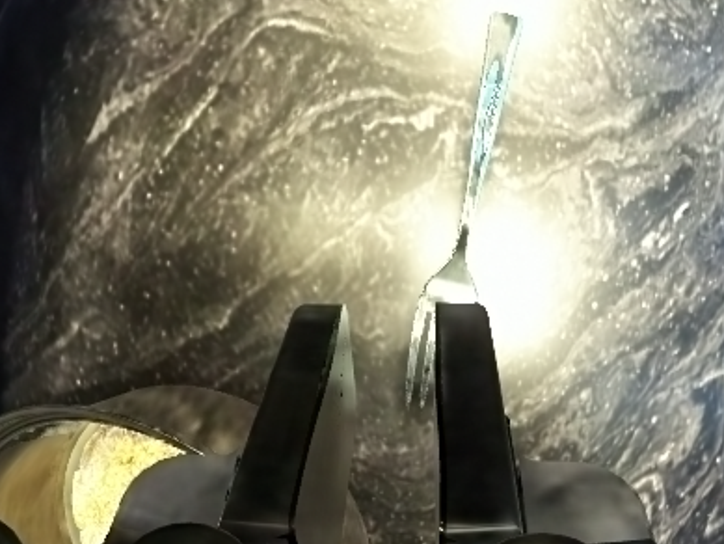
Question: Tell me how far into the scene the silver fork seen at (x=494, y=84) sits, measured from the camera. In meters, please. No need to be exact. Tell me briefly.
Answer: Maybe 0.24 m.

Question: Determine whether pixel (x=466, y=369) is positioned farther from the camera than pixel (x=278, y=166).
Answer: no

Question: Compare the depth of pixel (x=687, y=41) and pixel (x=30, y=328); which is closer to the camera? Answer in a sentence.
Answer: Pixel (x=687, y=41) is closer to the camera.

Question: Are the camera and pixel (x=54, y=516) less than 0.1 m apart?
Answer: no

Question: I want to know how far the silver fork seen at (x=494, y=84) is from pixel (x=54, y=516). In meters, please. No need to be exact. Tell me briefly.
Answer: Around 0.30 m.

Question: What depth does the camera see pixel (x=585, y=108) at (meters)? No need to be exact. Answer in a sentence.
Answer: The depth is 0.23 m.

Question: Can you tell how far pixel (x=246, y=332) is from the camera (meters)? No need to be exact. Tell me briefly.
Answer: Approximately 0.25 m.

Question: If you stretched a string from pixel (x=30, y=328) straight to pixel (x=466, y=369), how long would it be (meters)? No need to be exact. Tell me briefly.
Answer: Estimated: 0.28 m.

